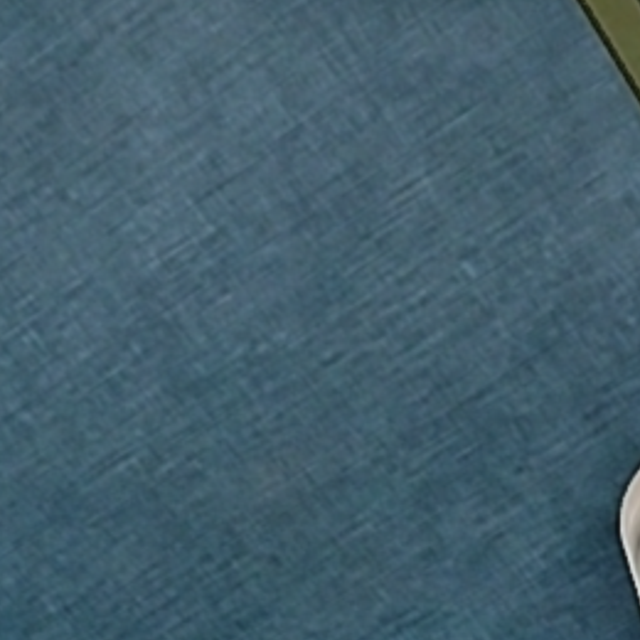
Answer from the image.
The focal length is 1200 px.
Input: what depth is the point at x=257, y=582 at
Output: 0.308m
Input: what depth is the point at x=606, y=87 at
Output: 0.256m
Input: what depth is the point at x=33, y=537 at
Output: 0.300m
